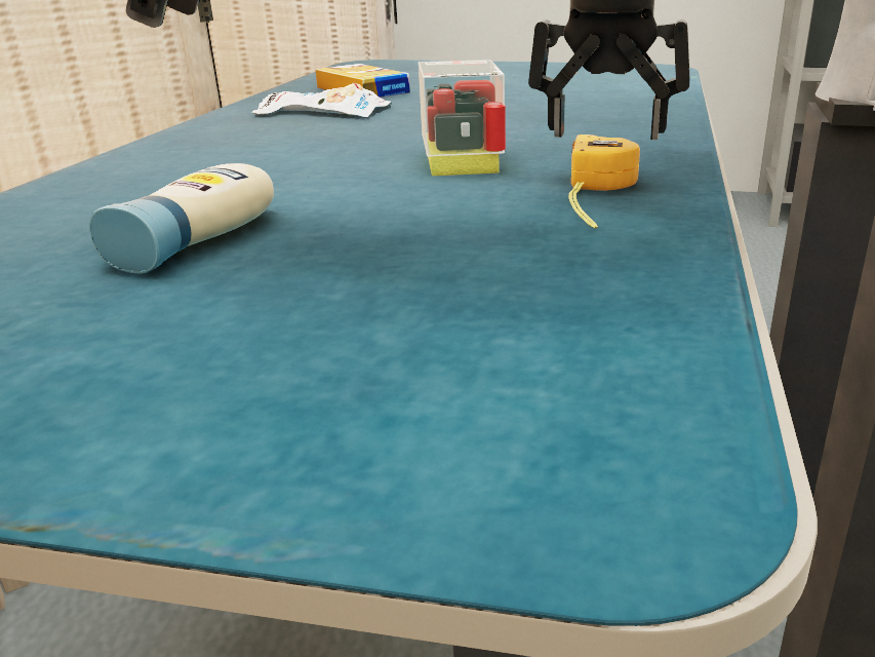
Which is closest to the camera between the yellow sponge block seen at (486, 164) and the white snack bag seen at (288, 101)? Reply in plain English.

That would be the yellow sponge block.

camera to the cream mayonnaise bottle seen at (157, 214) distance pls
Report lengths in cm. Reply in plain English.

I'd estimate 55.7 centimetres.

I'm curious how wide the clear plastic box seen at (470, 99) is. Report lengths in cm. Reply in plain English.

9.1 centimetres

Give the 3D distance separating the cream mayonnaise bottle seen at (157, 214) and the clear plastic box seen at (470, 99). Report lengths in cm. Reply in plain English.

Straight line: 33.3 centimetres.

